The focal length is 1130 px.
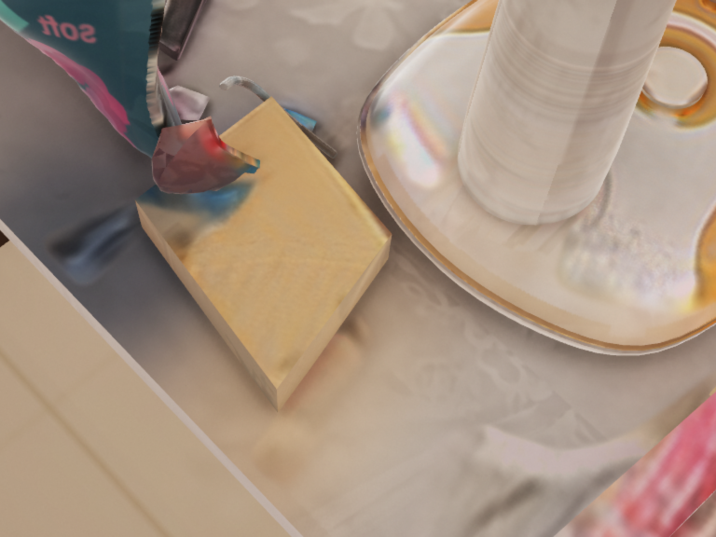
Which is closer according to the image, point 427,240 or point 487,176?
point 487,176

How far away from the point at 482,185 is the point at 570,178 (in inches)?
1.88

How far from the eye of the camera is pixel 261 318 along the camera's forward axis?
0.547m

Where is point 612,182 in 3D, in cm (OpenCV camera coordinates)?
(12.9, -4.4, 56.8)

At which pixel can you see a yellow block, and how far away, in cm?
[236,251], 56.5 cm

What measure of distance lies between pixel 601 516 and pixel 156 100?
295 millimetres

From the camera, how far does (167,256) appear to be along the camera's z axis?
0.588 m

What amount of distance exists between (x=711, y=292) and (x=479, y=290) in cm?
11.5

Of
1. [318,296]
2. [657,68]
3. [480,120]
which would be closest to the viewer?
[480,120]

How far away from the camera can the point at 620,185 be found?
568 millimetres

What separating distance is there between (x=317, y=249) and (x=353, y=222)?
25 millimetres

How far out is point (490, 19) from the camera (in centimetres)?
61.7

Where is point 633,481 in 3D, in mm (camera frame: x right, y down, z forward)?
(120, 93, 490)

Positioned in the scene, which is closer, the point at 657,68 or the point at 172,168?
the point at 172,168

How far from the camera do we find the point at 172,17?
657 millimetres

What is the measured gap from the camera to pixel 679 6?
24.55 inches

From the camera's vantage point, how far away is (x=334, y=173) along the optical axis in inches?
23.18

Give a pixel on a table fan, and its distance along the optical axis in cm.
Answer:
(547,142), 49.6 cm

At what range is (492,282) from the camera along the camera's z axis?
56.5 cm
